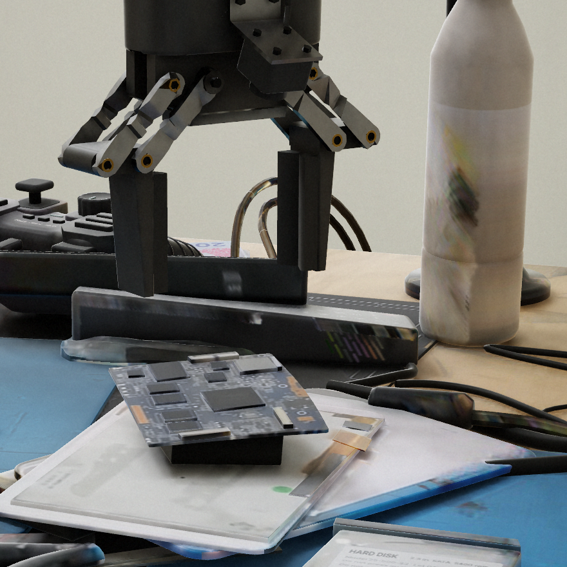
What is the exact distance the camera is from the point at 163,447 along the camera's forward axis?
0.884 meters

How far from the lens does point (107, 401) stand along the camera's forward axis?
1.034 m

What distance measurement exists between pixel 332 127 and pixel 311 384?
13.5cm

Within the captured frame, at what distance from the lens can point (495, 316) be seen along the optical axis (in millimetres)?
1142

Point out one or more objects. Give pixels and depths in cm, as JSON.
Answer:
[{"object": "black rectangular box", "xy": [29, 276], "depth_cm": 113.0}, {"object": "curved tube", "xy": [268, 182], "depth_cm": 135.2}, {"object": "white flat panel", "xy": [130, 486], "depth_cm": 84.1}, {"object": "black scissors", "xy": [33, 564], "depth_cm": 78.1}, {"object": "white bottle", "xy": [450, 310], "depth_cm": 114.2}, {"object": "blue circuit board", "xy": [270, 406], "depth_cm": 88.4}]

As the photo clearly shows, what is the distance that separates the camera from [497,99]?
1104 millimetres

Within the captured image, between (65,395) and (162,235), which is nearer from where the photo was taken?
(162,235)

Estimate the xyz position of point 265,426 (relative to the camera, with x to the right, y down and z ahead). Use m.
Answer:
(-0.007, 0.056, 0.865)

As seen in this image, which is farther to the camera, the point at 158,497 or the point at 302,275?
the point at 302,275

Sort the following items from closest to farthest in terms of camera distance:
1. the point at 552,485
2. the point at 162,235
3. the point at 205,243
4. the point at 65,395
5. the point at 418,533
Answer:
the point at 418,533 < the point at 552,485 < the point at 162,235 < the point at 65,395 < the point at 205,243

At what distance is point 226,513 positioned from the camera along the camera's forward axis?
820 mm

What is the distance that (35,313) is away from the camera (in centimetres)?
120.5

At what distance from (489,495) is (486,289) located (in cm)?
25.5

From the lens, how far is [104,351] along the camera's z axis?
3.591ft

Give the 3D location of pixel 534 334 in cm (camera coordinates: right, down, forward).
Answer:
(13.5, 2.7, 117.9)

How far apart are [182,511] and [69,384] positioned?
0.247 meters

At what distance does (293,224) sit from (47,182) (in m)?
0.297

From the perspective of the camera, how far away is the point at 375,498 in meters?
0.863
